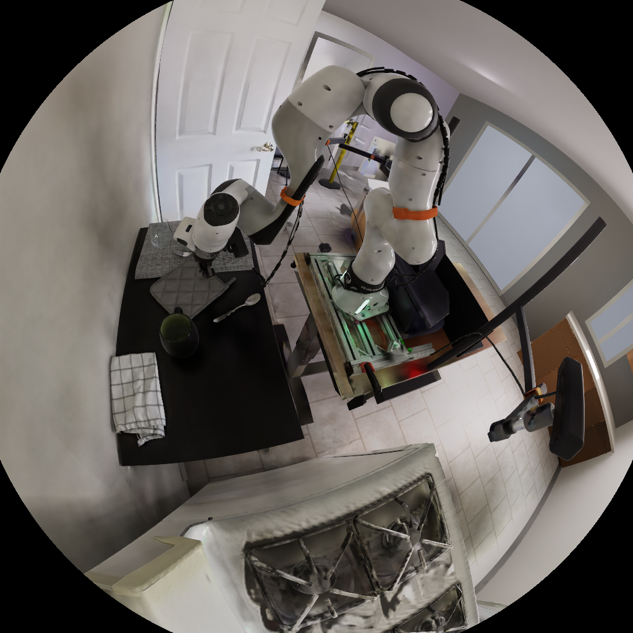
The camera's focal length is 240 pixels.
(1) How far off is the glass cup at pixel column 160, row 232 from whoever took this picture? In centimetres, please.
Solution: Approximately 69 cm.
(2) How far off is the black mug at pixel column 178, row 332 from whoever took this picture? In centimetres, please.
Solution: Approximately 61 cm.
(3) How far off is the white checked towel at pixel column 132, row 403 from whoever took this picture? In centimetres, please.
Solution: Approximately 45 cm.
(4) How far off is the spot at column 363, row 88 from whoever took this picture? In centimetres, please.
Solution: Approximately 26 cm.
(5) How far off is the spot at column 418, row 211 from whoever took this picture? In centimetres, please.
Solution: Approximately 45 cm.
